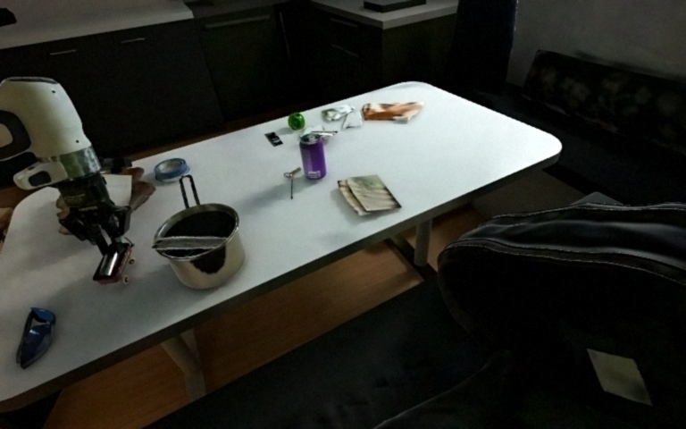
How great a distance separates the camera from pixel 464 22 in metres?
1.741

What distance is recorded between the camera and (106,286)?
757mm

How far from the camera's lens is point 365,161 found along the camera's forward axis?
1075 millimetres

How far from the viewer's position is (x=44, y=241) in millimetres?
891

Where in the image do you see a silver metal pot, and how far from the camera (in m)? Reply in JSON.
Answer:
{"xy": [212, 274], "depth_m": 0.706}

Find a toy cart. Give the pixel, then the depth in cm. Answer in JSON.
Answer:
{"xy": [126, 259], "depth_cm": 76.6}

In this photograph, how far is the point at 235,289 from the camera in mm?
725

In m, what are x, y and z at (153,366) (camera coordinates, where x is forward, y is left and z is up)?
(1.398, 0.756, -0.607)

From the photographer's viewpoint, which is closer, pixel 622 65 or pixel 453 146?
pixel 453 146

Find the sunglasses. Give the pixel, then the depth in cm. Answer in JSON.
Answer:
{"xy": [36, 348], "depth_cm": 63.1}

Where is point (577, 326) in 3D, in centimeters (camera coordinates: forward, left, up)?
(52.3, -34.9, -16.7)

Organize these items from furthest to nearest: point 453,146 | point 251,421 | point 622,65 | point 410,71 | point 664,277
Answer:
point 410,71, point 622,65, point 453,146, point 251,421, point 664,277

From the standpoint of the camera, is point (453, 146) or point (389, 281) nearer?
point (453, 146)

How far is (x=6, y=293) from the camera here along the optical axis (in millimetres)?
763

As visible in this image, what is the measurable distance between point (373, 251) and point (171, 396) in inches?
41.53

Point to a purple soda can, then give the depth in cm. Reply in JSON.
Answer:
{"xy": [309, 147], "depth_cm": 93.9}

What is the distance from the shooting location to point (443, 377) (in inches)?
30.06

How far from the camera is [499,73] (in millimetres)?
1698

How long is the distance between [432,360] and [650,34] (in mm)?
1550

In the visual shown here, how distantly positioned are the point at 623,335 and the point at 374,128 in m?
0.938

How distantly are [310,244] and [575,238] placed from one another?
522 millimetres
